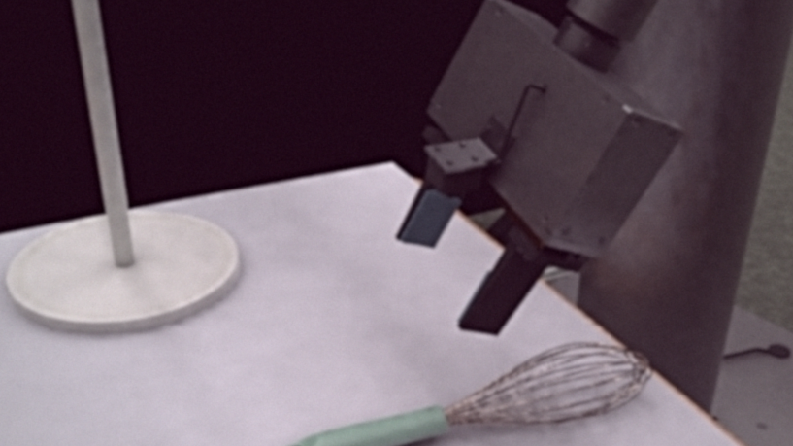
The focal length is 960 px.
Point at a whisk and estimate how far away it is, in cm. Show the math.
Position in the image: (407, 426)
Opposite edges: (315, 433), (650, 366)
Size in pixels = √((650 − 315)² + (433 − 366)²) = 342 px
True size ≈ 26.1 cm
Depth = focal length × true size / size in pixels = 960 × 26.1 / 342 = 73.3 cm
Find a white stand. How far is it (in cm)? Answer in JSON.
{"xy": [74, 284], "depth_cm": 86.5}
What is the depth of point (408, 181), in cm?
109.7
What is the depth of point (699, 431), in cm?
71.4
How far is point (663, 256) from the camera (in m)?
0.883
